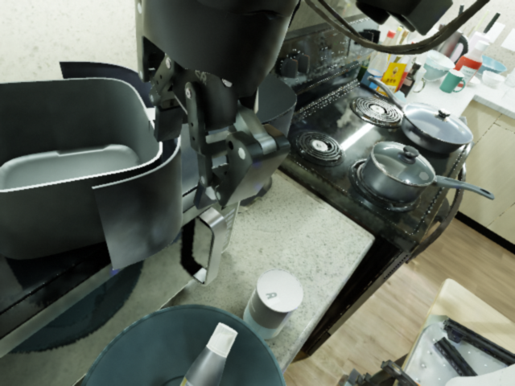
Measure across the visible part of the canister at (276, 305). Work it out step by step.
Physical size ~ 8.1 cm
Opposite edges: (254, 288), (290, 316)
Apparent size = sqrt((290 - 254)**2 + (316 - 288)**2) = 46 px
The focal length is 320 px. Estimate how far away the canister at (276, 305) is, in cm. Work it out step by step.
Depth = focal length * physical size / apparent size = 320 * 8.1 / 46 = 56.3 cm
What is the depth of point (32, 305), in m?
0.347
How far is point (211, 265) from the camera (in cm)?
57.7
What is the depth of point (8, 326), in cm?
32.9
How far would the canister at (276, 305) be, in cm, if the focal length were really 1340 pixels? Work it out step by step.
Depth = focal length * physical size / apparent size = 1340 * 8.1 / 46 = 236.0 cm
